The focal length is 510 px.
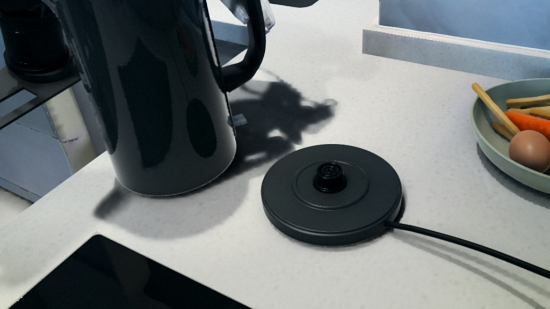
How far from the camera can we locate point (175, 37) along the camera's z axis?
45.4cm

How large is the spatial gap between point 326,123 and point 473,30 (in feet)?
0.781

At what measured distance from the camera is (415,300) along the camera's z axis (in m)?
0.414

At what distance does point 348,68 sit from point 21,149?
125.5cm

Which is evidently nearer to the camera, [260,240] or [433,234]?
[433,234]

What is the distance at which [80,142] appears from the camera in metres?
1.448

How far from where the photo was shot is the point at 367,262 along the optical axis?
0.450 meters

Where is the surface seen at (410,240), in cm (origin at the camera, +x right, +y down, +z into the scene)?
(12.3, 7.8, 46.5)

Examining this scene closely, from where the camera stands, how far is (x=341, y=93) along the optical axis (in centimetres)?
68.0

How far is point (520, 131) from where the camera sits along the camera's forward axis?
545 millimetres

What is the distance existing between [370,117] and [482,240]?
22.1 centimetres

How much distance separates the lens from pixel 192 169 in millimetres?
526

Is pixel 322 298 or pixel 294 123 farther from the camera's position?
pixel 294 123

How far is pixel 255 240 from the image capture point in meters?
0.481

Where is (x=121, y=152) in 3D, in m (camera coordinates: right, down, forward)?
(-0.155, -0.002, 0.515)

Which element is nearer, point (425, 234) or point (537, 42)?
point (425, 234)

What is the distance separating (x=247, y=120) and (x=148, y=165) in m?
0.171
